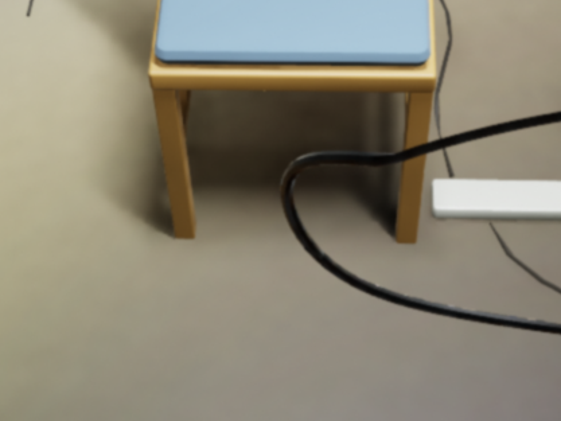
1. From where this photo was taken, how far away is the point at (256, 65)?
1.95 m
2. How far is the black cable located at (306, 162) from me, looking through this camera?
0.40 m
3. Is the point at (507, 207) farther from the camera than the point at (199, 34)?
yes
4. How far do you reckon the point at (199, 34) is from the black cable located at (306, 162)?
1.55 m
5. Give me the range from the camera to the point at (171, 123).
2.04 m
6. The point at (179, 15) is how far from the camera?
1.96 m
